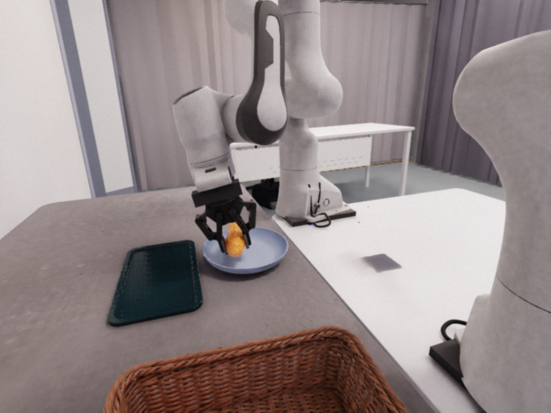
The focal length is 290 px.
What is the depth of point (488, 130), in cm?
29.2
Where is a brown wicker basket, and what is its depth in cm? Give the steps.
Pixel: (124, 397)
Edge pixels: (128, 369), (379, 369)
Size in the image = 379 - 128 = 251 px
True size ≈ 28.3 cm
Distance from the camera = focal length · true size / size in the image = 290 · 28.3 / 251 = 32.7 cm
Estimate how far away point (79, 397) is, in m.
0.371
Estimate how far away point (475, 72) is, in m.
0.297
